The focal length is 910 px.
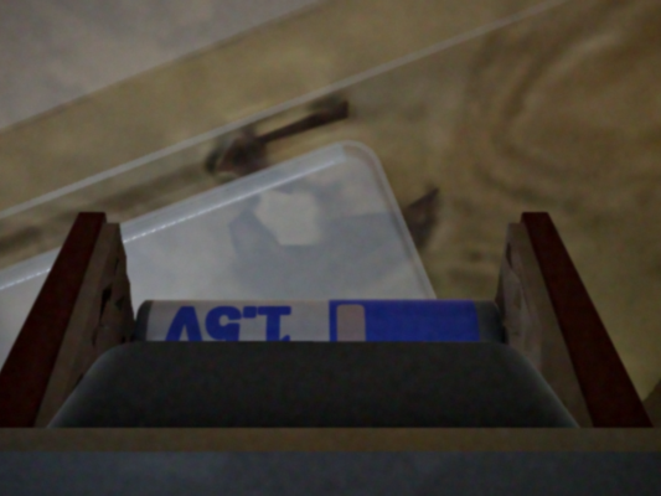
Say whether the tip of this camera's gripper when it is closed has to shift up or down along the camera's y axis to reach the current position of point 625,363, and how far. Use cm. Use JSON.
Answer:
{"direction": "down", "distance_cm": 2.2}

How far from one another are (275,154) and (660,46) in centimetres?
7.8

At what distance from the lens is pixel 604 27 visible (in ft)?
0.571

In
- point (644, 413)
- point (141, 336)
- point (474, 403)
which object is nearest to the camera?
point (474, 403)

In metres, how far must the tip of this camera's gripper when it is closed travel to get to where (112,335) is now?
0.029

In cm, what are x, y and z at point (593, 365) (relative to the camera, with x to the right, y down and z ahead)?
(2.8, 1.2, 9.6)

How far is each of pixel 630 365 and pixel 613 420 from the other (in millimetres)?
134

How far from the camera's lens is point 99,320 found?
10.8 centimetres

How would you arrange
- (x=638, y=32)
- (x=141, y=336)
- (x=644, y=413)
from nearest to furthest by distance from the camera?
(x=644, y=413) → (x=141, y=336) → (x=638, y=32)

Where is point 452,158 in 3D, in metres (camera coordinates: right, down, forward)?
(0.025, -0.019, 0.187)

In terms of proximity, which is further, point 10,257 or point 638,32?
point 10,257

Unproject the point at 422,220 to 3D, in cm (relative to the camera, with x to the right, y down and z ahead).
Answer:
(2.0, -0.6, 19.5)

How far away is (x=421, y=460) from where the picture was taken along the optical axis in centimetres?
3.0

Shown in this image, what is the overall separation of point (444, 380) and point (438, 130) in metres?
0.147

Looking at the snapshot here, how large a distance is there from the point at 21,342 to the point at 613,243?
13.9cm

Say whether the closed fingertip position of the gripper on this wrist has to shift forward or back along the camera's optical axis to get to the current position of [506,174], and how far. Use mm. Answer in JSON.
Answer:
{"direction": "forward", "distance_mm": 63}

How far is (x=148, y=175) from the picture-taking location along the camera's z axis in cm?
18.8

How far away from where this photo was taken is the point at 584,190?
0.630 feet

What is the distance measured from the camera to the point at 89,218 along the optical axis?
0.388 feet

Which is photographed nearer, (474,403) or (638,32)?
(474,403)

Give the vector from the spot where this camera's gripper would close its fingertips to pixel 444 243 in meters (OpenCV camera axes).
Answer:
(0.027, -0.006, 0.072)

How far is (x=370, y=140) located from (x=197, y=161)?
0.036 metres

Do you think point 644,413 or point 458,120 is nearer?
point 644,413

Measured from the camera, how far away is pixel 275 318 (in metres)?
0.119

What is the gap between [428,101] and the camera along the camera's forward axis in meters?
0.181

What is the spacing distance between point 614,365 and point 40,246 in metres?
0.136

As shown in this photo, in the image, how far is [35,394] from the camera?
92mm
